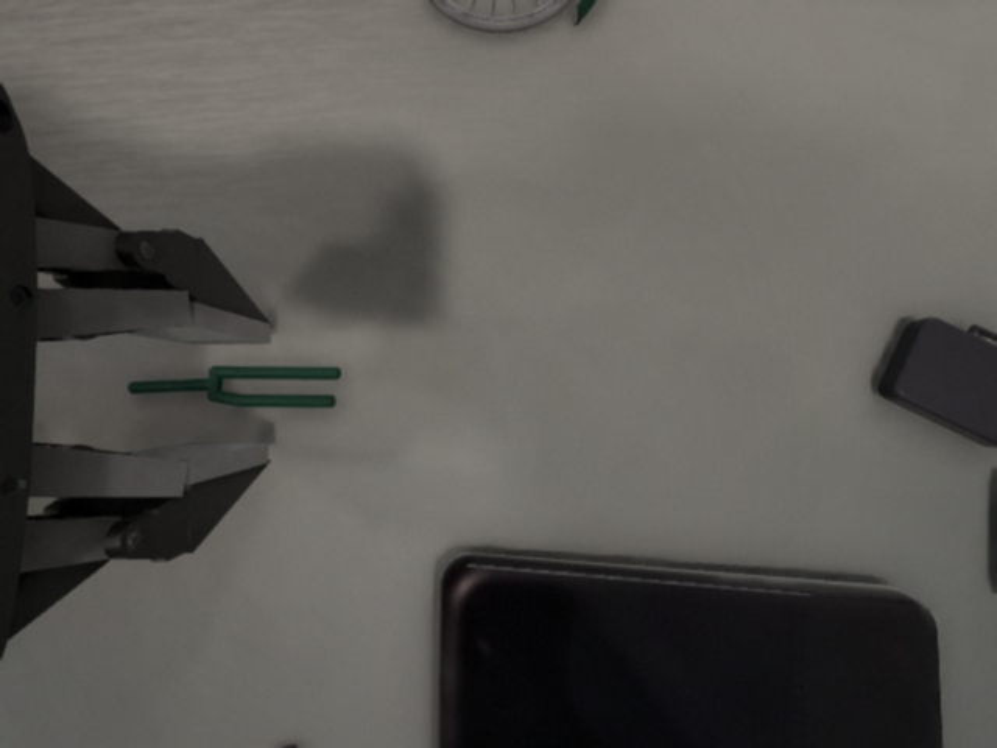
fingertips to the spoked wheel, full move in tool frame pls
In meters, please. Digits only. Positive means left and up and forward.
[-0.073, 0.134, 0.017]
Is the dark grey case positioned to the left or right of the gripper in this frame?
right
Is the surface at (x=508, y=407) less than 0.056 meters from the gripper's fingertips?
no
How far do you have to raise or lower the gripper, in its own frame, to point straight at the surface at (x=642, y=49) (meters)? Digits only. Count up as positive.
0.125
On which side, left or right, of the fingers is the surface at (x=173, y=597)?
left
In the direction the gripper is pointing, how far off is the dark grey case (meters)? Digits only.
0.011
L/R offset to the surface at (x=642, y=49) from the tips (meters)? Digits only. Count left as positive.
-0.138
